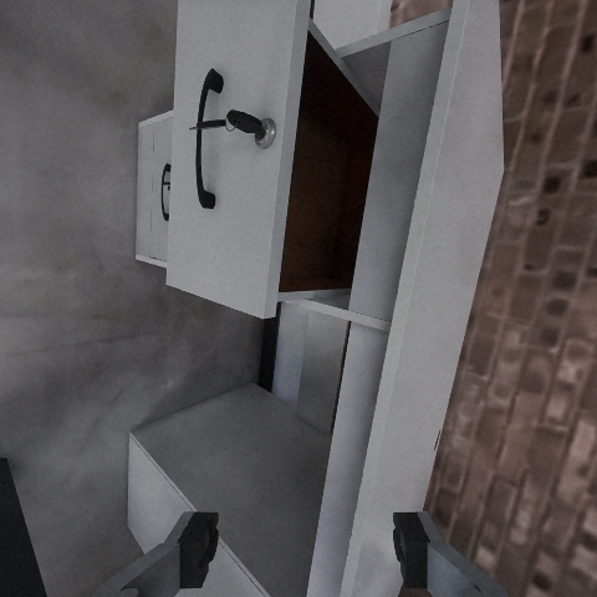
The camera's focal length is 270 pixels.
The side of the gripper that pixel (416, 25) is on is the right.
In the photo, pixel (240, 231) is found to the left of the gripper.
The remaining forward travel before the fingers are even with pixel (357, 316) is 21.5 cm.
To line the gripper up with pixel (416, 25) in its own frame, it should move 10.7 cm right and 38.4 cm up.
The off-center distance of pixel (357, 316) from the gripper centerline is 5.5 cm right.
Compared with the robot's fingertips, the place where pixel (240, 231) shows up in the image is higher.
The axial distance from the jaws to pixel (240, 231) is 12.0 cm.
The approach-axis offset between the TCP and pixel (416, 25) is 15.9 cm.
